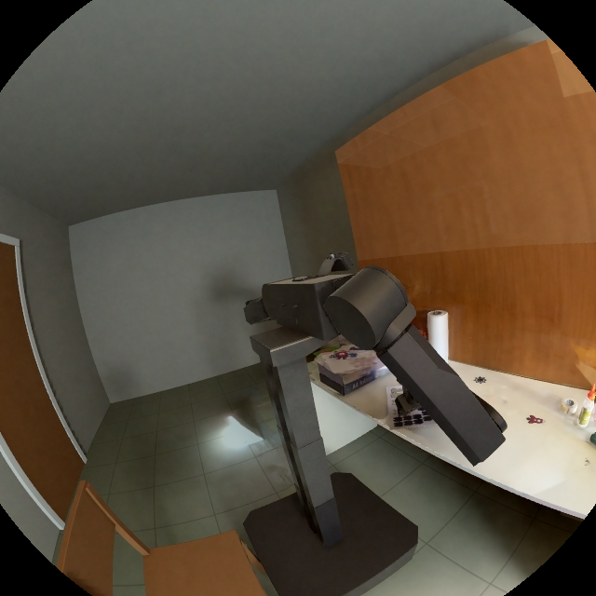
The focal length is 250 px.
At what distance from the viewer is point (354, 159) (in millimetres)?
1345

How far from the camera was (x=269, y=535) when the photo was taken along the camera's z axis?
731 mm

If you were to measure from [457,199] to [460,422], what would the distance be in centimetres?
92.0

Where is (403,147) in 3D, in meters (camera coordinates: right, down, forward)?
(0.529, -0.753, 1.015)

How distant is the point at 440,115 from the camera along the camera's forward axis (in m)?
0.77

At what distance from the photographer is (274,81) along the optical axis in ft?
3.79

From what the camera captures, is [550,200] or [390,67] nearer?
[550,200]

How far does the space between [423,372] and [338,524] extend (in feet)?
2.50

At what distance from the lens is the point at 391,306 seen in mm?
395

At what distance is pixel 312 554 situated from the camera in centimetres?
61.0

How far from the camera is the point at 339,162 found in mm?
1469

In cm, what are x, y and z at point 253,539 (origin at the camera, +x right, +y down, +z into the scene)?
(-19.1, 104.5, 70.6)

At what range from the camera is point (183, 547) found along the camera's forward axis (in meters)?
0.52

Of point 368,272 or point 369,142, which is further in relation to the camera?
point 369,142

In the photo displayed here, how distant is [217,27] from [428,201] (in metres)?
1.32

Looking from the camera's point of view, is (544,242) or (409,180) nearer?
(544,242)

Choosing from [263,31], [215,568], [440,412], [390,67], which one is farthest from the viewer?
[390,67]

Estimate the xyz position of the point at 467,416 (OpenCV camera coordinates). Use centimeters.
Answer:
(30.2, 21.1, 33.7)

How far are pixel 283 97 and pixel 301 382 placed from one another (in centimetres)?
179.0

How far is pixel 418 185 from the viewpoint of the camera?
1.02 m

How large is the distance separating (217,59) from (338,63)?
0.72 metres

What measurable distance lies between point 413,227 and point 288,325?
2.890 ft

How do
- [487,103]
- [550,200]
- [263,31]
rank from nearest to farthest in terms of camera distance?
[550,200] < [487,103] < [263,31]
